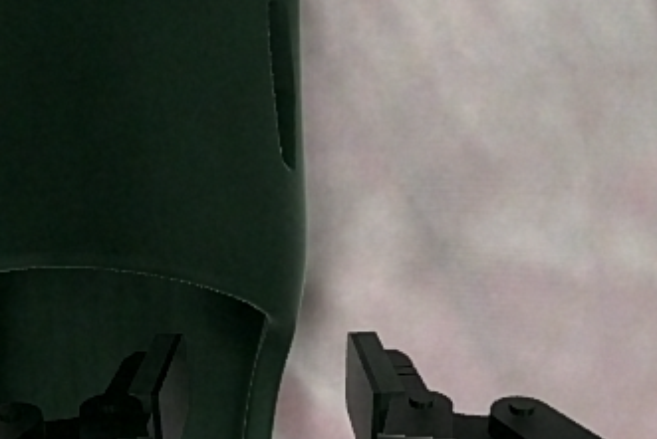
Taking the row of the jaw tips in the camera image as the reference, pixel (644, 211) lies above it.
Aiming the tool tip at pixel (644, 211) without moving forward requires 12.8 cm to the right and 3.3 cm up.
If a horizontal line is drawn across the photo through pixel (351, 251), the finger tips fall below it.
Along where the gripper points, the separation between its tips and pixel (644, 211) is 4.0 cm.
